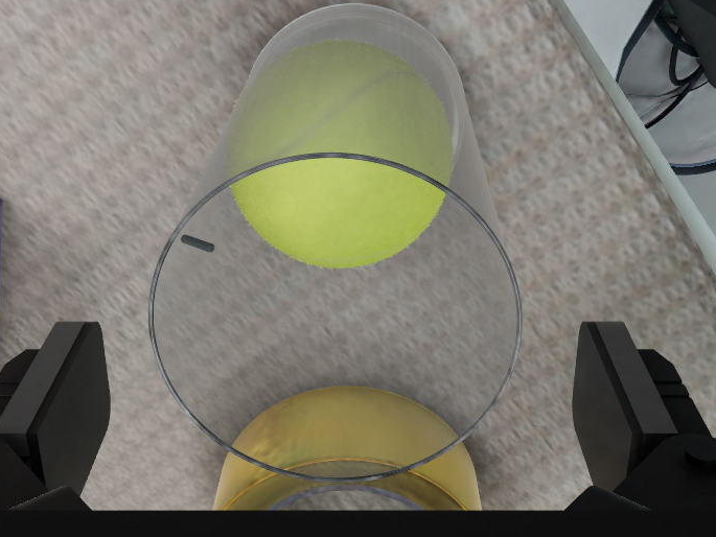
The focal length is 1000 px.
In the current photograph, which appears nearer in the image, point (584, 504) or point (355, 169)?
point (584, 504)

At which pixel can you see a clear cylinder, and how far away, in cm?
[305,335], 27.1 cm

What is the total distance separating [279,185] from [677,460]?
15.5 cm

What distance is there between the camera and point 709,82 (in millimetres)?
1053

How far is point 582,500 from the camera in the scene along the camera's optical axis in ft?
0.394

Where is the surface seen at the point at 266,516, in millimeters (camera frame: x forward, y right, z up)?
(25, -2, -6)

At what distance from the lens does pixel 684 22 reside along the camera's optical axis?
0.972 metres

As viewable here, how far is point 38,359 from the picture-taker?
16.2 centimetres

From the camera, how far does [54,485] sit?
152mm

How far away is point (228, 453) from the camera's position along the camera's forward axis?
391 millimetres

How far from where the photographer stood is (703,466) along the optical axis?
0.133m

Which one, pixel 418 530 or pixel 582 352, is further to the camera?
pixel 582 352

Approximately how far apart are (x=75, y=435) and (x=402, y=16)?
0.199 metres

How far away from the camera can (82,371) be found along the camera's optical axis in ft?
0.547

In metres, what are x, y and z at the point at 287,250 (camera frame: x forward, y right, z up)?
(0.285, -0.020, 0.005)

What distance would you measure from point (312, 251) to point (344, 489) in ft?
0.337
